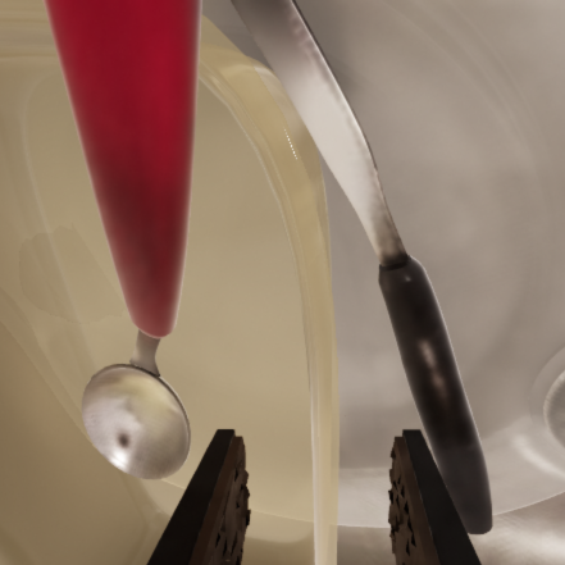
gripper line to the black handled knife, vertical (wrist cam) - up by 3.0 centimeters
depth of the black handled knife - 10.1 centimeters
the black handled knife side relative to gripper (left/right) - right
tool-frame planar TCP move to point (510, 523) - right by 8.3 centimeters, down by 8.2 centimeters
